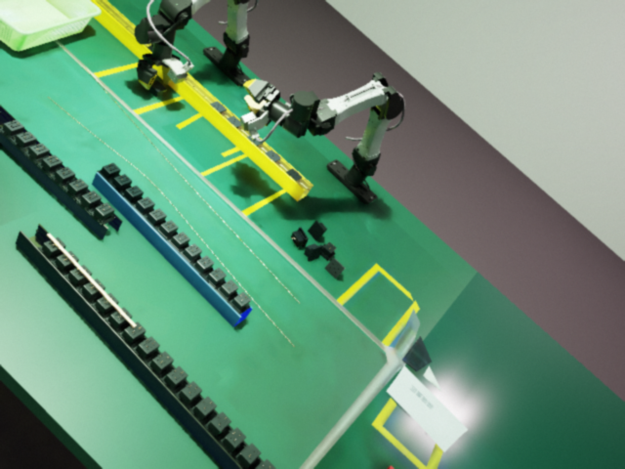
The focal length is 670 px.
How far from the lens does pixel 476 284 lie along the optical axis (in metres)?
2.258

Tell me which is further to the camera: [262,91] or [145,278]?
[262,91]

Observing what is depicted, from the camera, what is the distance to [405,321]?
193.8 cm

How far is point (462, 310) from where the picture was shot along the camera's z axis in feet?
6.951

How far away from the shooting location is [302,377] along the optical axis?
1.601 m

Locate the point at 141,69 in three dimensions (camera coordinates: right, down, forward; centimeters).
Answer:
(-51.0, -49.0, 198.3)

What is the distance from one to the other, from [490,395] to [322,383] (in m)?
0.571

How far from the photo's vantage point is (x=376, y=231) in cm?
217.8

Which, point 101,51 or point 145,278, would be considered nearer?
point 145,278

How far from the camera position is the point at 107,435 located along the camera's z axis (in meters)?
1.266

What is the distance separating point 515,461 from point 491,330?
461 millimetres

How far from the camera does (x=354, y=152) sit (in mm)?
2188

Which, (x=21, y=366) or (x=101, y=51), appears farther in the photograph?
(x=101, y=51)

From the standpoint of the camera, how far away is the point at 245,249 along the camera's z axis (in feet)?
5.925

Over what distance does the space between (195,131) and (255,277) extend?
1.862 feet

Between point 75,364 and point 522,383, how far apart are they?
4.332ft

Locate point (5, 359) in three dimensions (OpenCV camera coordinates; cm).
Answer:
(-58.4, 23.7, 126.7)
